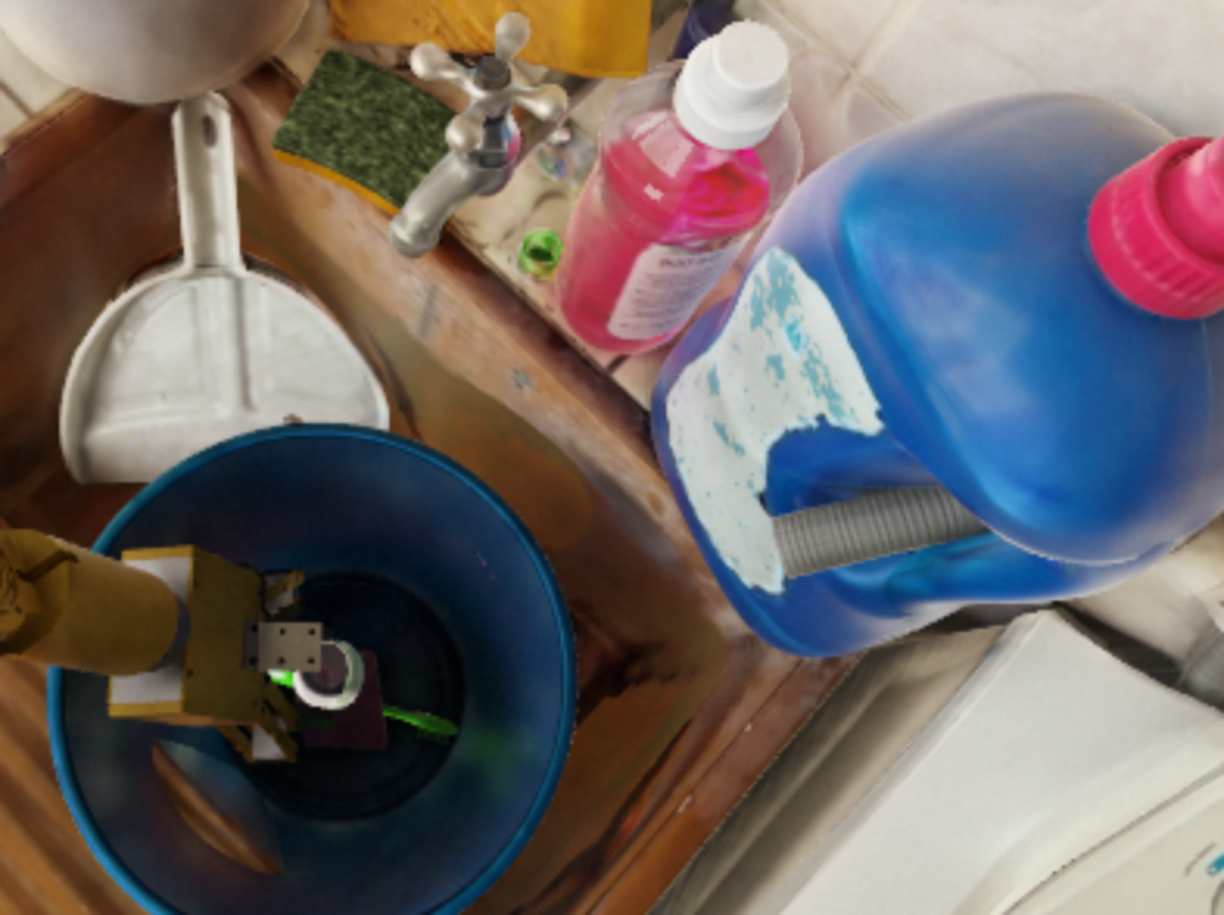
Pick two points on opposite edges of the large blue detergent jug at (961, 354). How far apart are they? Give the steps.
Physical size ≈ 18.1 cm
Opposite edges: (874, 137), (1060, 600)
Apparent size = √((1060 − 874)² + (600 − 137)²) = 499 px
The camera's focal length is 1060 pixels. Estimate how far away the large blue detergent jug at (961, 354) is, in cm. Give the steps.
Distance = focal length × physical size ÷ apparent size = 1060 × 18.1 ÷ 499 = 38.4 cm
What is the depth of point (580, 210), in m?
0.533
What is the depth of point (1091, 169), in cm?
33.0
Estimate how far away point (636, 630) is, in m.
0.815
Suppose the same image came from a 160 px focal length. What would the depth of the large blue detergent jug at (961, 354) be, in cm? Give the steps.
Distance = focal length × physical size ÷ apparent size = 160 × 18.1 ÷ 499 = 5.8 cm
